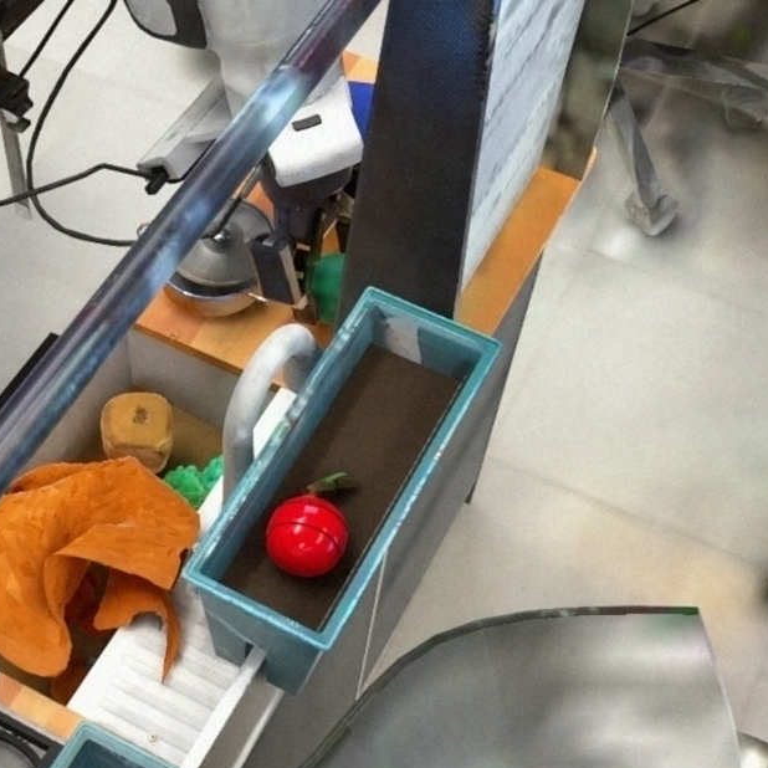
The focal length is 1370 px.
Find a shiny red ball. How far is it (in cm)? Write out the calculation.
Location: (312, 549)
Edge pixels: (275, 512), (346, 531)
Apparent size = √((346 − 275)² + (531 − 512)²) = 73 px
Physical size ≈ 4.6 cm
Depth = focal length × physical size ÷ apparent size = 1370 × 4.6 ÷ 73 = 86.3 cm
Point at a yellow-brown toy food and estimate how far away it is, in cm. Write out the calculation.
Location: (142, 434)
Edge pixels: (102, 433), (172, 433)
Apparent size = 172 − 102 = 70 px
Physical size ≈ 5.8 cm
Depth = focal length × physical size ÷ apparent size = 1370 × 5.8 ÷ 70 = 113.5 cm
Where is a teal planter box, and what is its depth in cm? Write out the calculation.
Location: (430, 370)
Edge pixels: (212, 642), (405, 300)
Apparent size = √((405 − 212)² + (642 − 300)²) = 393 px
Physical size ≈ 26.8 cm
Depth = focal length × physical size ÷ apparent size = 1370 × 26.8 ÷ 393 = 93.4 cm
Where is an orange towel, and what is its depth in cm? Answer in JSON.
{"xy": [44, 516], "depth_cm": 101.2}
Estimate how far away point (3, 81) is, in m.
1.195
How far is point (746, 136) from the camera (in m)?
2.110
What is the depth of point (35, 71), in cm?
218.6
